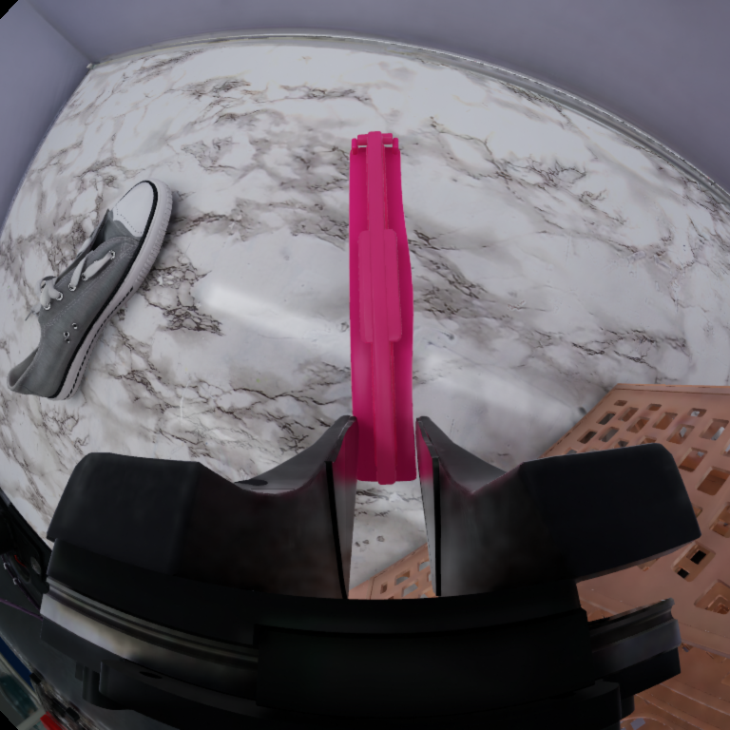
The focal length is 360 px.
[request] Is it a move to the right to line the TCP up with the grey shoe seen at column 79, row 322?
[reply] No
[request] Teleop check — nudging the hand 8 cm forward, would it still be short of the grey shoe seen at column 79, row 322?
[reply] Yes
